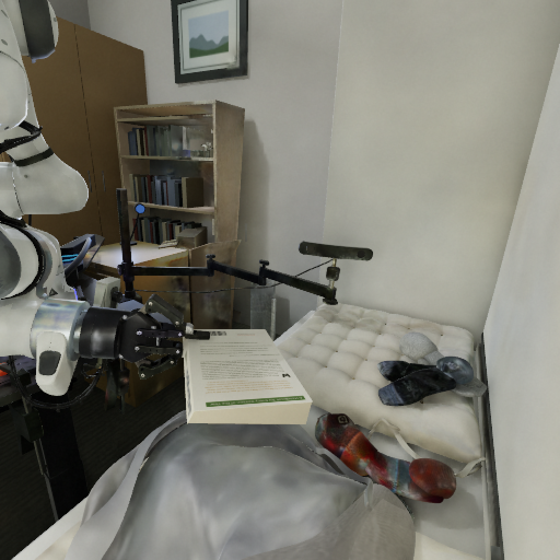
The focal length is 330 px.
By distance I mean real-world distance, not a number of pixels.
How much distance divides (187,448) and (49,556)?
6.14 inches

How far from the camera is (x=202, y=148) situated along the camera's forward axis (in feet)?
7.035

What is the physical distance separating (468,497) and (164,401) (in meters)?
1.549

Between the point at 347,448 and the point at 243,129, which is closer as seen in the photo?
the point at 347,448

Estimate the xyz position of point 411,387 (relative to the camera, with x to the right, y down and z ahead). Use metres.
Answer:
(0.222, 0.182, 0.549)

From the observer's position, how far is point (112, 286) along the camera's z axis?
53.9 cm

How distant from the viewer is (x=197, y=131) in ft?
6.819

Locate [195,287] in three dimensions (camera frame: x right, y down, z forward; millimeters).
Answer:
(-488, 41, 1875)

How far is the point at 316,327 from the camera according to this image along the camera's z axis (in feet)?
2.678

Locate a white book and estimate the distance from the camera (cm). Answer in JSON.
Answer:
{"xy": [226, 365], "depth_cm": 43.7}

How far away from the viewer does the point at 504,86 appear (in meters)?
0.682

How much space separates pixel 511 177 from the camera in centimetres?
71.6

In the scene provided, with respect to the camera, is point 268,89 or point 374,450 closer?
point 374,450

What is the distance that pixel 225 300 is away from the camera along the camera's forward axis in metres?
2.166

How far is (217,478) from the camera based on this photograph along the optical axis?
0.372 meters

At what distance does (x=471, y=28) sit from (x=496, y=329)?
626mm

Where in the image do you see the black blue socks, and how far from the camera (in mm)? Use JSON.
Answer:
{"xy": [406, 392], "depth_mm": 546}

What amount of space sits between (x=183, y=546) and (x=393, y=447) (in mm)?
352

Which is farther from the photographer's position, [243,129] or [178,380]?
[243,129]
